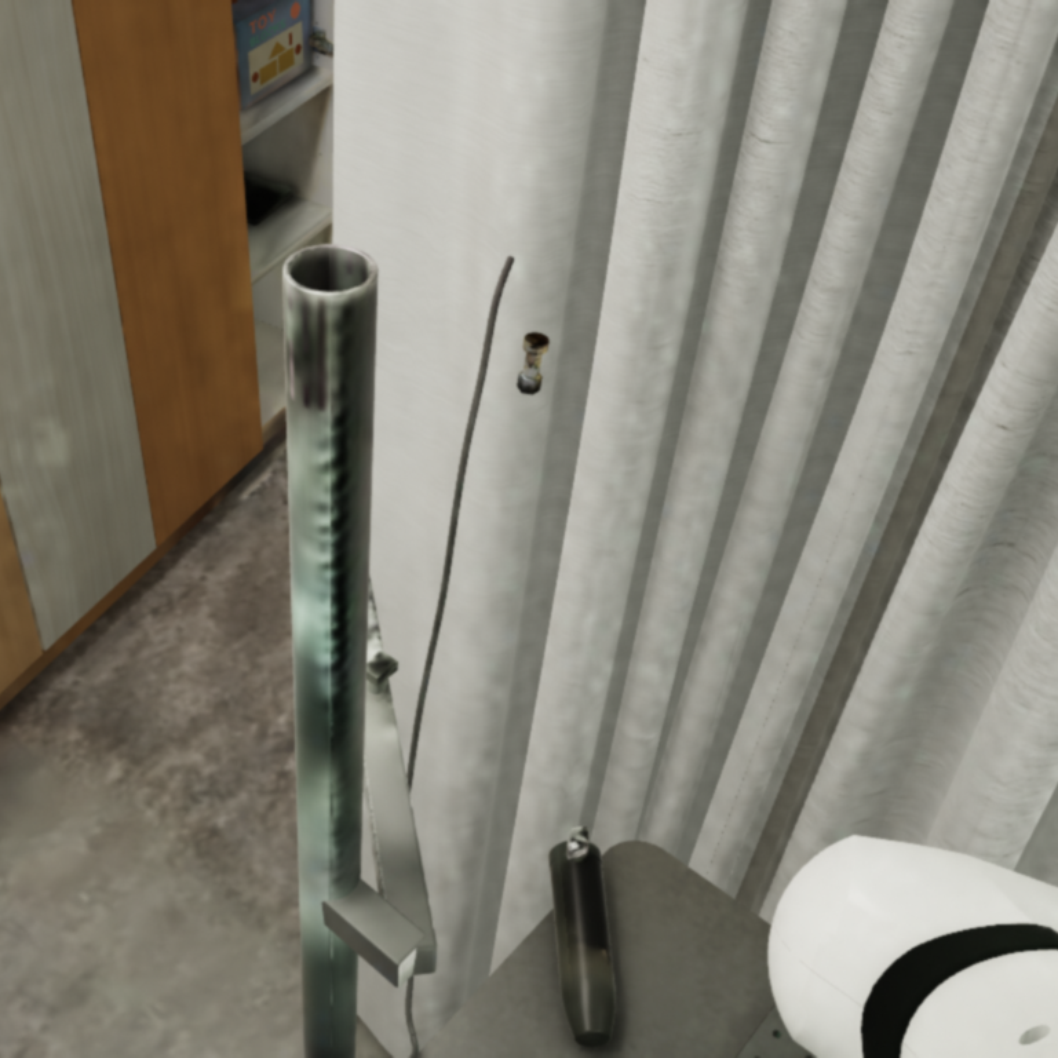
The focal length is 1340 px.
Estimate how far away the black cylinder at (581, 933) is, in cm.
94.5
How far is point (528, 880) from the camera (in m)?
1.449
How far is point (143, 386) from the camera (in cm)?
224.8
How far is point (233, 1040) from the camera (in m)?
1.939
